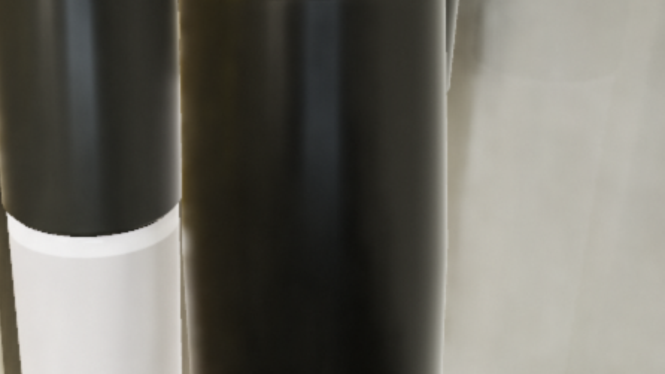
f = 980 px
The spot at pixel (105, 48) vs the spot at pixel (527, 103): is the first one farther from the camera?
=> Nope
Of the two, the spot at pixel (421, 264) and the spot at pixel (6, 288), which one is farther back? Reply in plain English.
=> In terms of distance to the camera, between the spot at pixel (421, 264) and the spot at pixel (6, 288) the larger belongs to the spot at pixel (6, 288).
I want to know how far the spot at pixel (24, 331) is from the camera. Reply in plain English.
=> The picture puts the spot at pixel (24, 331) at a depth of 3.9 in.
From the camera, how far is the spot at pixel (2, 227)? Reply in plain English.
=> From the viewpoint of this photo, the spot at pixel (2, 227) is 4.1 in away.
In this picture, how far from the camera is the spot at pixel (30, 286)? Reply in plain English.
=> The range from the camera to the spot at pixel (30, 286) is 3.7 in.
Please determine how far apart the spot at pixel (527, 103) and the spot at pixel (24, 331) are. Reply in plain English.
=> As the crow flies, the spot at pixel (527, 103) to the spot at pixel (24, 331) is 2.3 in.
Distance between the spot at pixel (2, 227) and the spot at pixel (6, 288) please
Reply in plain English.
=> Straight-line distance, the spot at pixel (2, 227) to the spot at pixel (6, 288): 0.3 in.
